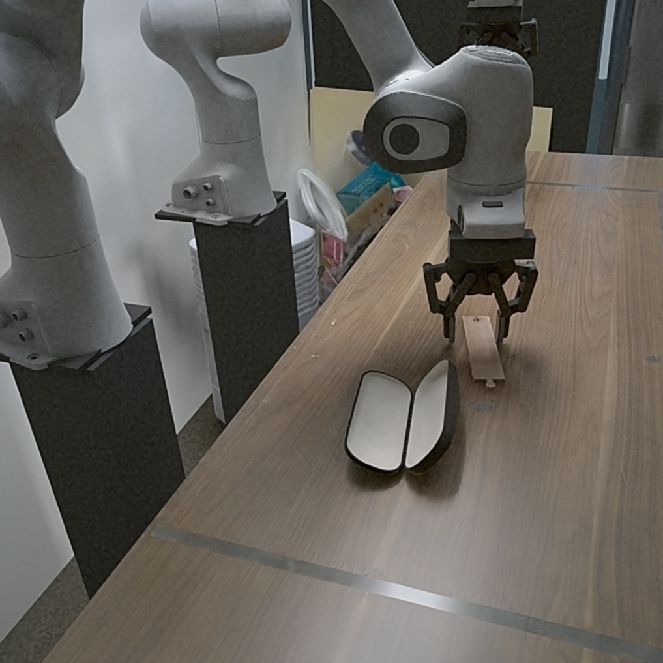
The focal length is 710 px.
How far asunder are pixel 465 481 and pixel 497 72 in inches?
16.00

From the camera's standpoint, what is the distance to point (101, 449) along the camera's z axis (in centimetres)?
97.9

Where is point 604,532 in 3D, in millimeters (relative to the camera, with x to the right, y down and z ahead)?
(241, 178, 625)

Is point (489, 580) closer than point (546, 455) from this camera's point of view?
Yes

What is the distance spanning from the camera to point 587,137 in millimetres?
2599

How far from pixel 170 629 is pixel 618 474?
0.44m

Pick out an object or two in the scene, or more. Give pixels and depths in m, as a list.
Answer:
- glasses case (435,426): 0.755 m

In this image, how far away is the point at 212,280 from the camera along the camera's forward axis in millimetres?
1406

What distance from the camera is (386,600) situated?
57.5cm

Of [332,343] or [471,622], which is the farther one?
[332,343]

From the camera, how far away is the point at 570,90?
8.317 feet

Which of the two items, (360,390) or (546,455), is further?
(360,390)

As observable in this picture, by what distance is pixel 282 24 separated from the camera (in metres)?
1.19

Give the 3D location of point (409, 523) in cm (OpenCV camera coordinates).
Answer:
(7.1, 17.6, 64.5)

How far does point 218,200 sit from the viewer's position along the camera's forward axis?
1309 mm

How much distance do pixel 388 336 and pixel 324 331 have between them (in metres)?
0.09

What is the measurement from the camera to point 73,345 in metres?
0.91

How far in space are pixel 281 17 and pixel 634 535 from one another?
0.97 meters
